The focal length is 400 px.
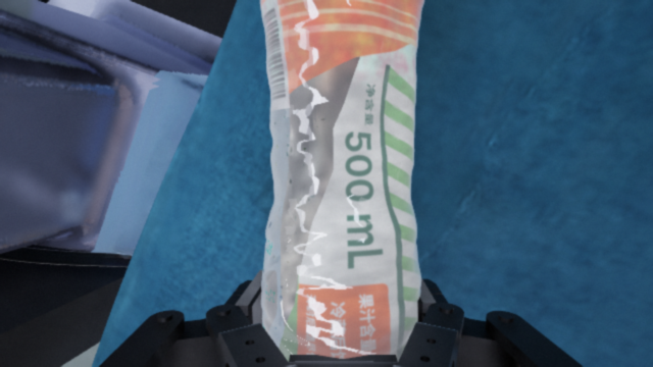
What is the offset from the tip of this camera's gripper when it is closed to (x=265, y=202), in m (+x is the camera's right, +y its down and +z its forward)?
(-0.043, -0.037, 0.070)

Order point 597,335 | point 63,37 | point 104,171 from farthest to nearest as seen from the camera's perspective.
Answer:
1. point 104,171
2. point 63,37
3. point 597,335

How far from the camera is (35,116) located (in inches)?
13.96

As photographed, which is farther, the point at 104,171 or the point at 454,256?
the point at 104,171

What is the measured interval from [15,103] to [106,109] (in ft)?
0.31

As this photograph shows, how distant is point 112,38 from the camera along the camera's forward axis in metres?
0.52

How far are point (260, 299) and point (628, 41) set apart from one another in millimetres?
205

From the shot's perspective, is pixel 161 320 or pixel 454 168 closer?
pixel 161 320

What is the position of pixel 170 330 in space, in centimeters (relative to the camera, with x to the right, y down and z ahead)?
(-4.9, 4.7, 12.6)

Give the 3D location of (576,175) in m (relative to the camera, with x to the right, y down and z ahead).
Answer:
(0.127, -0.004, 0.202)

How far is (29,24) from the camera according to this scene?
38.8cm

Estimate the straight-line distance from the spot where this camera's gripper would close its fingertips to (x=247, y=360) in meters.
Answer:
0.08

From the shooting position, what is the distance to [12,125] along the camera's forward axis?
340mm

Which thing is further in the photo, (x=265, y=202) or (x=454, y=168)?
(x=265, y=202)

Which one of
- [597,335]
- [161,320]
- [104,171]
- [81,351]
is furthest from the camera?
[81,351]

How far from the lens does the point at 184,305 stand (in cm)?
28.1

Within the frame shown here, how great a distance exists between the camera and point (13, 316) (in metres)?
0.43

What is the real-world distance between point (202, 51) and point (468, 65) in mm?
527

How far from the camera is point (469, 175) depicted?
0.710 feet

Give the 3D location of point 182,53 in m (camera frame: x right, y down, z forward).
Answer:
(-0.229, -0.206, 0.631)

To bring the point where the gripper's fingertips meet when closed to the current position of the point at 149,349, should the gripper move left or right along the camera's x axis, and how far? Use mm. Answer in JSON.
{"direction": "left", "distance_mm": 56}

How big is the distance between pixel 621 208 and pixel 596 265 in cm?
3.2

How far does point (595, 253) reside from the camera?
20.5cm

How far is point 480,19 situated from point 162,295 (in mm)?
268

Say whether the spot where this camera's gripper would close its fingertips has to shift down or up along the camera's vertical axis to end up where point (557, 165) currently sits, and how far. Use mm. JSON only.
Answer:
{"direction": "up", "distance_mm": 58}

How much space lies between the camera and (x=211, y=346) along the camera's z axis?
13.2 cm

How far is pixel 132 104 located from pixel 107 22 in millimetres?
286
